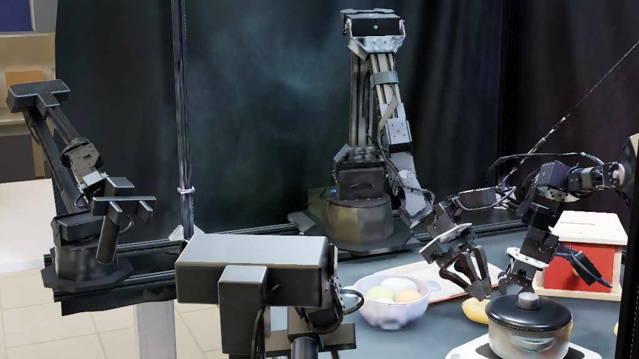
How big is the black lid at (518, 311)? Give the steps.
Physical span ≈ 11.3 cm
Endpoints: (485, 311), (569, 311)
Span in the image = 569 − 485 = 84 px
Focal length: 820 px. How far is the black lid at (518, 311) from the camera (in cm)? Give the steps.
Distance = focal length × physical span ÷ span in the image = 820 × 11.3 ÷ 84 = 110.3 cm
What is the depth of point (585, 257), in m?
1.240
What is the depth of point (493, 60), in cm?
183.7
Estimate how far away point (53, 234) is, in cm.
140.6
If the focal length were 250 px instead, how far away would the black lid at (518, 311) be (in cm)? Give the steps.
Distance = focal length × physical span ÷ span in the image = 250 × 11.3 ÷ 84 = 33.6 cm
